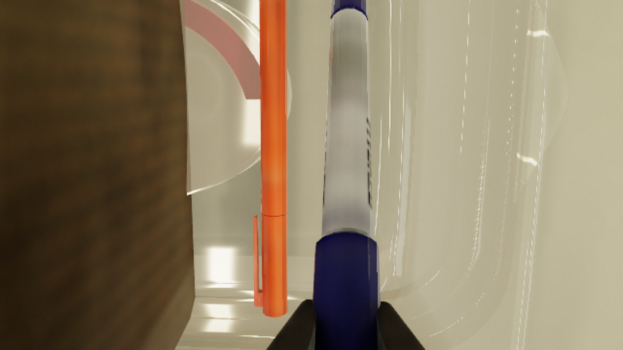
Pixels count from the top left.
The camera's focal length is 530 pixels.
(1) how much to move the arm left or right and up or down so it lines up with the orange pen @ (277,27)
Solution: left: 2.5 cm and up: 4.5 cm
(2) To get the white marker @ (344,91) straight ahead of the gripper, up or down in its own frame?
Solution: up
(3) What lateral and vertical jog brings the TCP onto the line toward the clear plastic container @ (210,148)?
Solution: left: 5.0 cm and up: 0.2 cm
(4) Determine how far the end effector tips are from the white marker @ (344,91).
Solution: 5.8 cm
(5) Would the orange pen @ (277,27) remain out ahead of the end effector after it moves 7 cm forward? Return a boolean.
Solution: true
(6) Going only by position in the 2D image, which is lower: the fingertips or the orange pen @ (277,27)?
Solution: the fingertips
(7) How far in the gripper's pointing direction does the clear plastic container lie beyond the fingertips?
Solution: 8.8 cm
